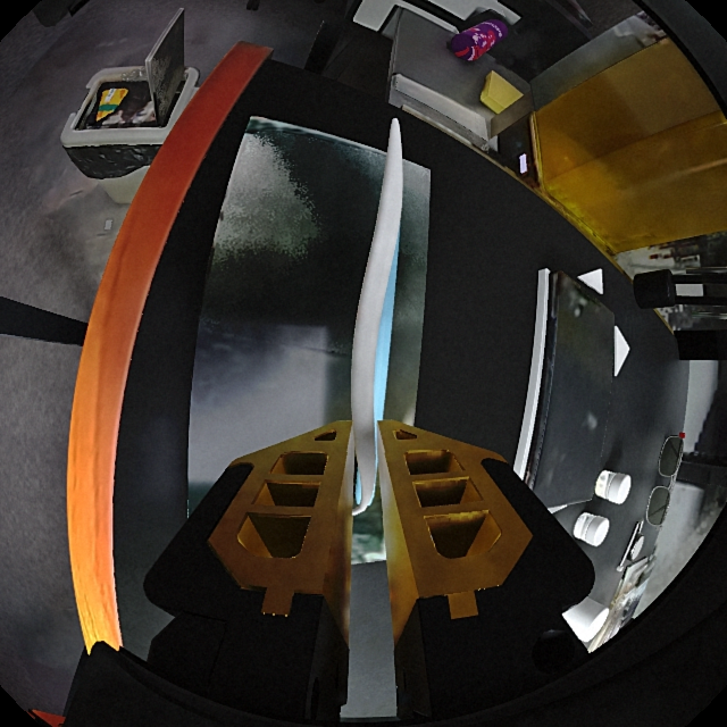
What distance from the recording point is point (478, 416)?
16.9cm

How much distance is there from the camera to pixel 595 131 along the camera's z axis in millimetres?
210

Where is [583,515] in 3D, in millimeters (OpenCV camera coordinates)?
(181, 125, 215)

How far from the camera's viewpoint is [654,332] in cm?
28.1

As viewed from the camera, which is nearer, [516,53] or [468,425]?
[468,425]

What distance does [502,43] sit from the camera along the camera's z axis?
0.51 meters

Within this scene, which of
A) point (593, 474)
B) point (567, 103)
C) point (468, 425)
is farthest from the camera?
point (567, 103)

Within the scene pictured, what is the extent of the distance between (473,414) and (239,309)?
0.12m

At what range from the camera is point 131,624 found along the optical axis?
9.8 centimetres

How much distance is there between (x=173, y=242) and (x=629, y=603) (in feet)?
2.08

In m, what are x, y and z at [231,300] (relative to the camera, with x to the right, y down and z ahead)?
(-0.049, -0.023, 0.116)

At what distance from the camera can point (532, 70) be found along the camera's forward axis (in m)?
0.58

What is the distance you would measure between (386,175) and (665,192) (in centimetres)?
31.9

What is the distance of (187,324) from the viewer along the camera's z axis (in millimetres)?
116

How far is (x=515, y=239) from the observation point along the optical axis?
182mm

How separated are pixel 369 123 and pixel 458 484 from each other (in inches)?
6.82

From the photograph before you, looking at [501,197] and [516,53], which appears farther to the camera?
[516,53]

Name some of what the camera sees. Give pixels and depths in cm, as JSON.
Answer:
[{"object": "dark rectangular slab", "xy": [562, 328], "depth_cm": 17.4}, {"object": "purple container", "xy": [478, 43], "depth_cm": 39.5}, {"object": "white dental probe", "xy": [378, 265], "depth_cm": 9.2}]
